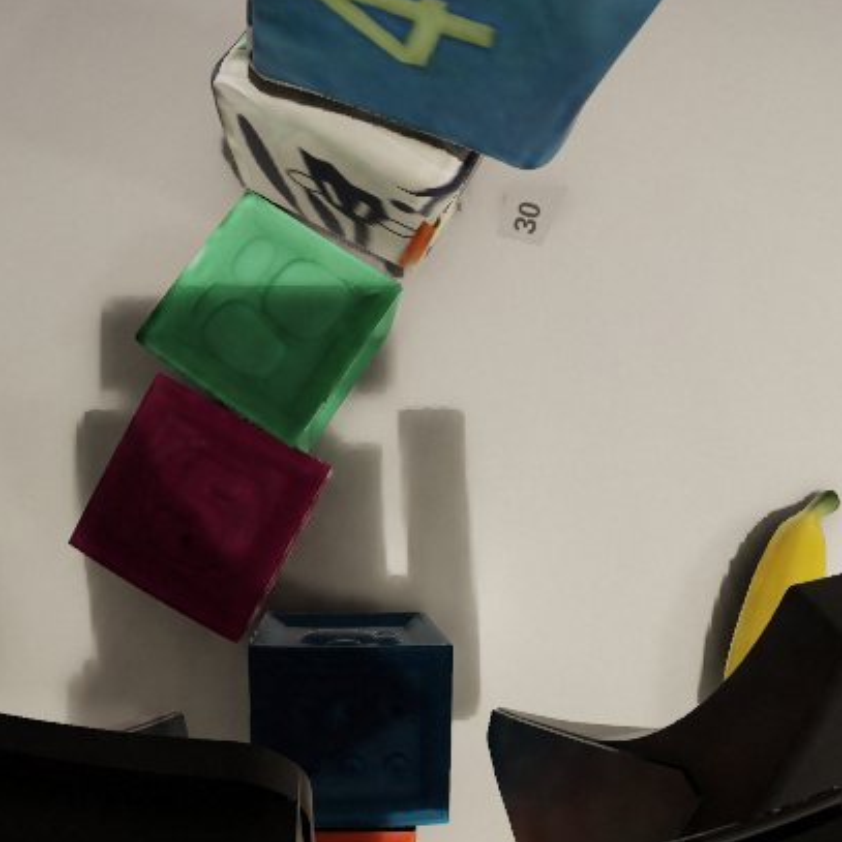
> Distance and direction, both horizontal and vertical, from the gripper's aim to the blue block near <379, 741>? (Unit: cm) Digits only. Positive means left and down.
-1.1, 2.0
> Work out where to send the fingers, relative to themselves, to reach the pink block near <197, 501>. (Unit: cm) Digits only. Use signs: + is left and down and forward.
3.6, -4.0, 4.3
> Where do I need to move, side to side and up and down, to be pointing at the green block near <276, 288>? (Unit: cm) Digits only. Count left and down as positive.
1.6, -9.0
